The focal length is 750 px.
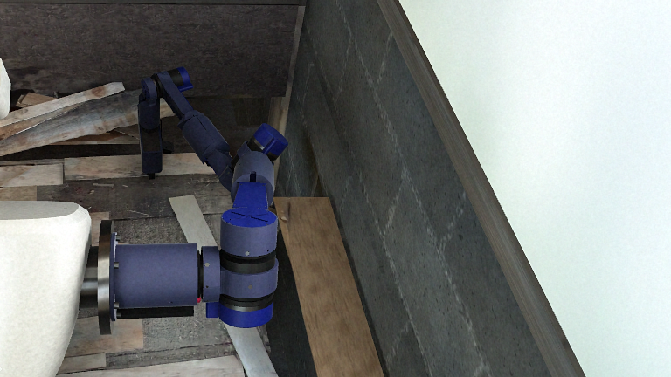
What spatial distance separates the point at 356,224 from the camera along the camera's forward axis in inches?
65.24

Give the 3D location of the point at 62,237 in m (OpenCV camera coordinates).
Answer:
(-0.364, 0.066, 1.005)

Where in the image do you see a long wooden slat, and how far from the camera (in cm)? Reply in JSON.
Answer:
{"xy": [38, 107], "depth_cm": 187.5}

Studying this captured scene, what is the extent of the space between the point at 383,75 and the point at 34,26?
0.886 metres

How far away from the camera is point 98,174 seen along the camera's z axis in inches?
72.77

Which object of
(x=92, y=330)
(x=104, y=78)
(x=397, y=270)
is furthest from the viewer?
(x=104, y=78)

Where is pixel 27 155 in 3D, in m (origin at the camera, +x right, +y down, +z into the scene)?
(-0.893, -0.095, 2.187)

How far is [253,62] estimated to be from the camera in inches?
79.57

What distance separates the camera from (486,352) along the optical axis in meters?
1.117

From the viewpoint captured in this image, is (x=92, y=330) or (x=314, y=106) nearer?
(x=92, y=330)

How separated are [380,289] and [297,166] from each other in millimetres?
698

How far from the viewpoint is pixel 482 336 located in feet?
3.689

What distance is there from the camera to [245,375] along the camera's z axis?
5.169ft

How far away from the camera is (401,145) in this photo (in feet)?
4.558

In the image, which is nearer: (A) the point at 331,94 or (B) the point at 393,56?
(B) the point at 393,56

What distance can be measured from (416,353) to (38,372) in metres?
0.661

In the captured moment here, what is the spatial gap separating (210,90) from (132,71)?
217mm

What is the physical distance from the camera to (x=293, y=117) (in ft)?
7.034
